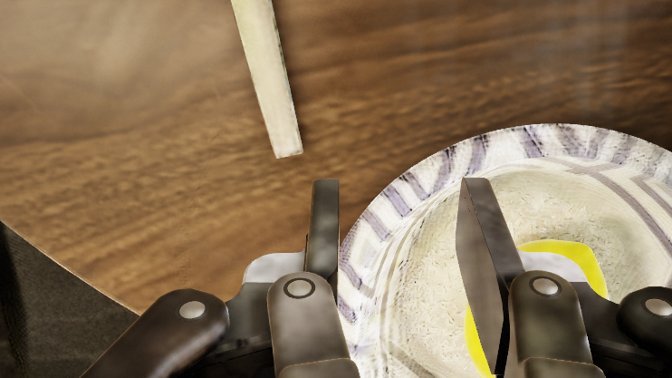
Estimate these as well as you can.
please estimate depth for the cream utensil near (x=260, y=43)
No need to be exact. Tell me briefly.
About 9 inches from the camera.
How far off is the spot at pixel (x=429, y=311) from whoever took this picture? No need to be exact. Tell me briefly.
It's 10 inches away.
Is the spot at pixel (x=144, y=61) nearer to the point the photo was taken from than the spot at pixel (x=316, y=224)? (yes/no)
No
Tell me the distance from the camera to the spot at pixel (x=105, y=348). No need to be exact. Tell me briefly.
The depth is 61 inches.
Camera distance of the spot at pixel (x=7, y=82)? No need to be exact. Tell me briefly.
Its depth is about 9 inches.
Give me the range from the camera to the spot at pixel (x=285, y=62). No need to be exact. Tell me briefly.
Maybe 9 inches.
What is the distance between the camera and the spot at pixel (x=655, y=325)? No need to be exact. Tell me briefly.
Approximately 4 inches.
